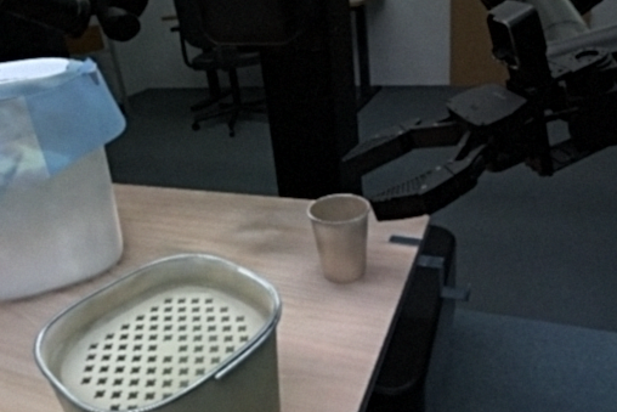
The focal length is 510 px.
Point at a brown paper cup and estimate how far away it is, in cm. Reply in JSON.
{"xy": [344, 249], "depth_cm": 55.1}
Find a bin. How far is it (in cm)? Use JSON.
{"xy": [17, 133], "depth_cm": 51.8}
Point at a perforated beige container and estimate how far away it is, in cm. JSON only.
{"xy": [153, 283], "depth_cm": 41.4}
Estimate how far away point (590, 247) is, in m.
1.753
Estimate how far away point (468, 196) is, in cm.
219.8
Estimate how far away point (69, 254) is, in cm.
61.2
